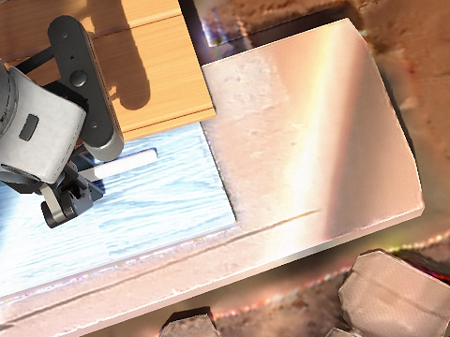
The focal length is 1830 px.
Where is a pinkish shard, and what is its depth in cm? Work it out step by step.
Position in the image: (403, 316)
Opposite edges: (343, 280), (446, 329)
Apparent size = √((446 - 343)² + (329 - 280)²) = 114 px
Actual size ≈ 10.4 cm
Distance = focal length × actual size / apparent size = 1830 × 10.4 / 114 = 166.9 cm
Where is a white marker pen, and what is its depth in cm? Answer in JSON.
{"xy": [92, 176], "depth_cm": 161.3}
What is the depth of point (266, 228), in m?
1.619
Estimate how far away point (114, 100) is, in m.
1.642
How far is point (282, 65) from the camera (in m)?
1.665
